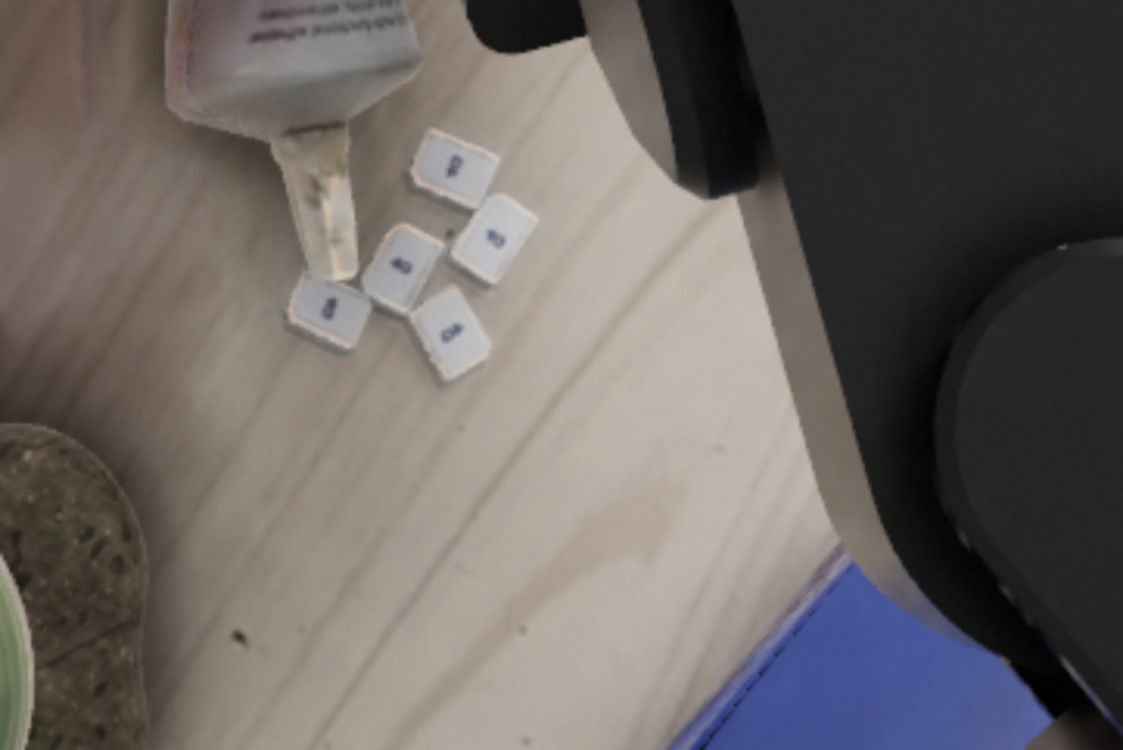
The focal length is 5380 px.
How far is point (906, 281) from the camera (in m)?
0.61
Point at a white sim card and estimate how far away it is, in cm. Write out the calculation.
Location: (499, 219)
Opposite edges: (469, 270), (518, 202)
Apparent size = sqrt((518 - 469)^2 + (270 - 202)^2) = 84 px
Physical size ≈ 1.3 cm
Depth = focal length * physical size / apparent size = 5380 * 1.3 / 84 = 83.3 cm
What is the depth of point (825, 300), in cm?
60.7
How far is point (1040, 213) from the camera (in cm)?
60.8
